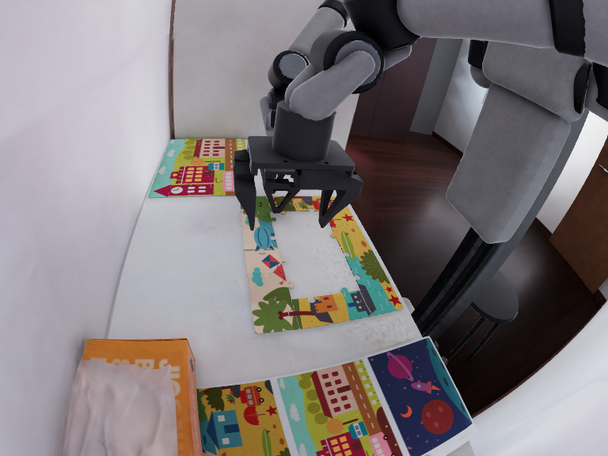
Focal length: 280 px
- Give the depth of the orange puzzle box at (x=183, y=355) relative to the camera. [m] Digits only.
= 0.242
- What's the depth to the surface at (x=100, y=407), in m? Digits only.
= 0.164
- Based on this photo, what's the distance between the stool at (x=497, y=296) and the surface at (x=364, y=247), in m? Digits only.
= 0.762
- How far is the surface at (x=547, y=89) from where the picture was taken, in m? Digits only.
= 0.263
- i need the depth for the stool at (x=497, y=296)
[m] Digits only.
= 0.870
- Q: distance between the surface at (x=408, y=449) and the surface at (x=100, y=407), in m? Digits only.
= 0.332
